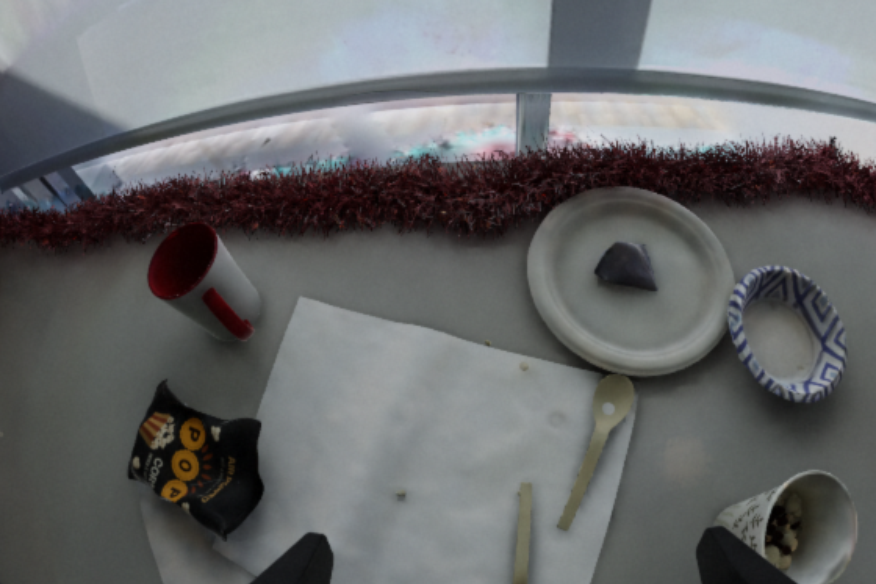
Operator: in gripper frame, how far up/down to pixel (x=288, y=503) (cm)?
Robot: 21.0cm down
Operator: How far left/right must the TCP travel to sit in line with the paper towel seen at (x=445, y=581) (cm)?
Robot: 4.6cm to the left
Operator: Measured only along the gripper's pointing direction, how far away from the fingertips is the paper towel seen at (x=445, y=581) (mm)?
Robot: 145mm
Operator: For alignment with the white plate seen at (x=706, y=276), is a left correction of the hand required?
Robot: no
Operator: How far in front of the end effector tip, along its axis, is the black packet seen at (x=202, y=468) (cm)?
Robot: 17.7cm
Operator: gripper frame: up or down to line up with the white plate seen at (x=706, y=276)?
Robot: down
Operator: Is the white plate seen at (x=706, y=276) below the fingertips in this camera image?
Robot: no
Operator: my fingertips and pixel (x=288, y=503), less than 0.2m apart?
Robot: no
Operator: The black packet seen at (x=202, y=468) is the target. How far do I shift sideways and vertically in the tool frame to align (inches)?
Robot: 10.5in to the left, 6.8in down
